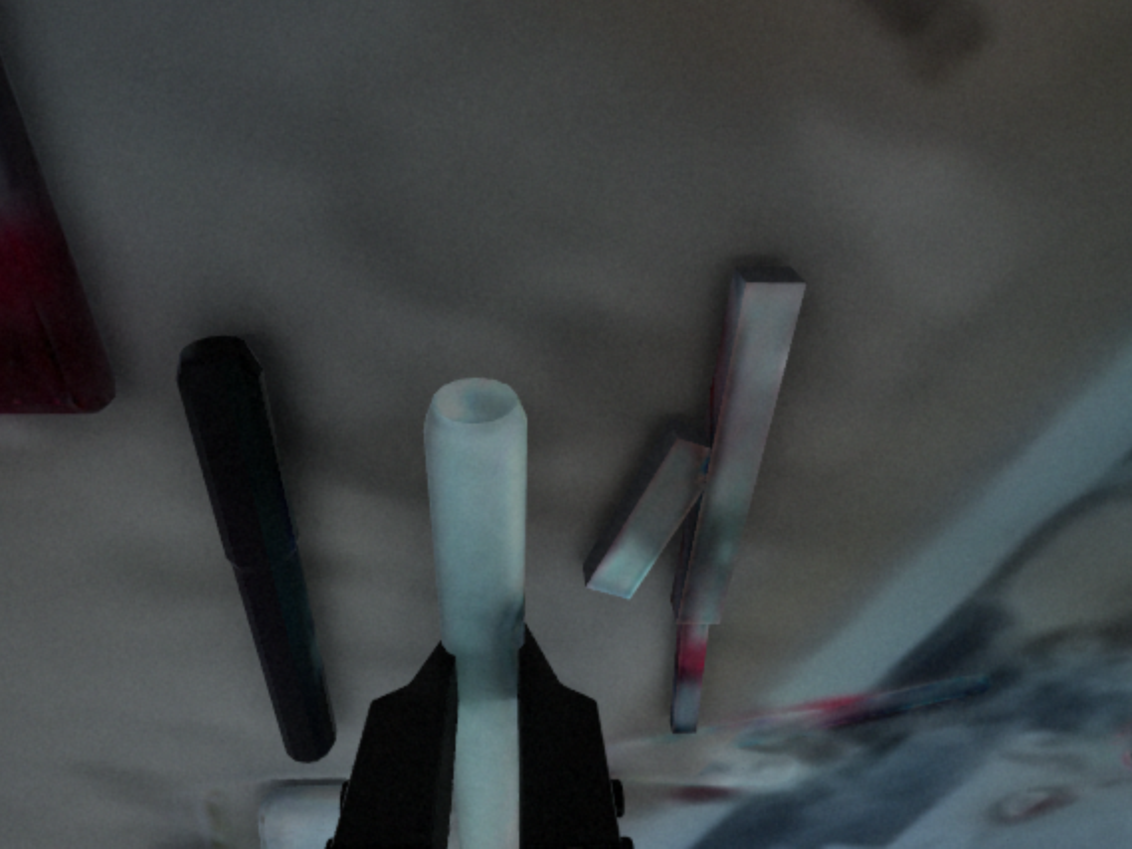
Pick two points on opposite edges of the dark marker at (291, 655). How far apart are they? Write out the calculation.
Real size ~ 1.5 cm
Edges: (260, 665), (319, 648)
Apparent size = sqrt((319 - 260)**2 + (665 - 648)**2) = 61 px
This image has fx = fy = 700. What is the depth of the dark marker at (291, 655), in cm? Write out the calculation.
Depth = focal length * real size / apparent size = 700 * 1.5 / 61 = 17.2 cm
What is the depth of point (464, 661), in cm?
12.5
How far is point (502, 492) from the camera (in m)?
0.104
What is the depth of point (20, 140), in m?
0.116
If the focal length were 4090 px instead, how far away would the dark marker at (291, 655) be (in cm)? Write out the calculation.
Depth = focal length * real size / apparent size = 4090 * 1.5 / 61 = 100.6 cm
